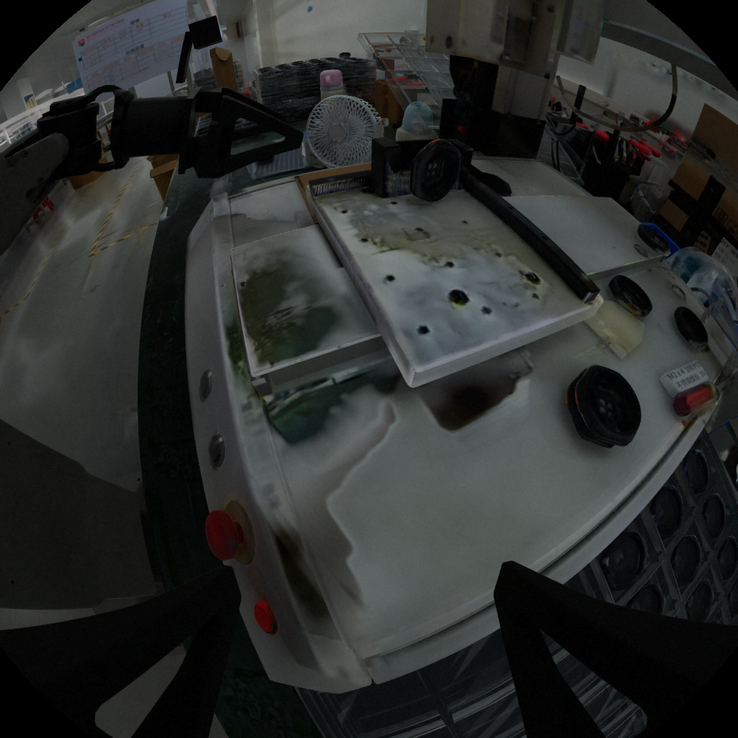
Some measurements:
Looking at this photo, would you say pixel (292,99) is nearer to the camera than the round black housing at (602,401)? Write 1 for yes and 0 for no.
Answer: 0
dist pixel (560,573) to the white desk fan at (347,125), in centimeters? Tell me briefly.
Answer: Straight line: 65.2cm.
Please report the distance between the lens and the white plate at (414,256). (in centimeters) Tell me briefly.
Answer: About 18.3cm from the camera.
what is distance of the red cylinder at (702,399) to the camera
(in centimeters) Answer in a sentence.
Answer: That's 15.2cm.
For this image, is the camera closer to pixel (469,143) or not, when compared with pixel (180,153)? Write 1 for yes and 0 for no.
Answer: 0
How far away does the white desk fan at (347,125) sit from the point where this was shot, in centimeters? Answer in a sentence.
Answer: That's 45.1cm.
